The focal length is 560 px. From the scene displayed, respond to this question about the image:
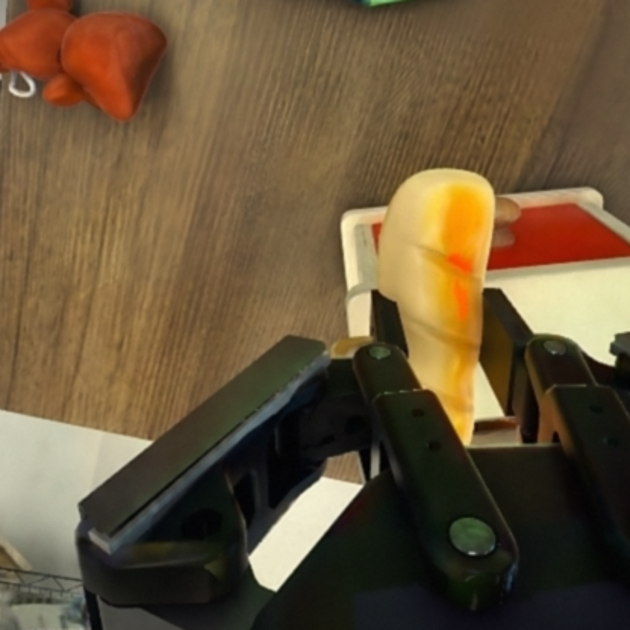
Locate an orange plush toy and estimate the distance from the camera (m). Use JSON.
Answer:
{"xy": [67, 55], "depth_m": 0.244}

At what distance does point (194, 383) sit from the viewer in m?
0.370

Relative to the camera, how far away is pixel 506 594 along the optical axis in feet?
0.235

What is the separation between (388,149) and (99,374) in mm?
228

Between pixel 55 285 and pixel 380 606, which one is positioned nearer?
pixel 380 606

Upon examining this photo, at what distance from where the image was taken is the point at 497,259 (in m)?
0.242

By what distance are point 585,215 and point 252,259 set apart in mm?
186

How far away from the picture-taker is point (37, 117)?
0.965 feet

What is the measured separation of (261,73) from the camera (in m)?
0.280

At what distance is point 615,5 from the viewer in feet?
0.846

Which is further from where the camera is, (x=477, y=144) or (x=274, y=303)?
(x=274, y=303)

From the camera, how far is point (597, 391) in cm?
10.2

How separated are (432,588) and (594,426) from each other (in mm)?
40

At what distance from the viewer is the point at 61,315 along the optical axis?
0.349 meters

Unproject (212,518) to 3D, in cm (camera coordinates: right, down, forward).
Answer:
(-1.5, 3.0, 8.7)

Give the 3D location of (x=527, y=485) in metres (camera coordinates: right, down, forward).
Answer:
(0.035, 0.027, 0.091)

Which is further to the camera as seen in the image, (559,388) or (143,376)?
(143,376)
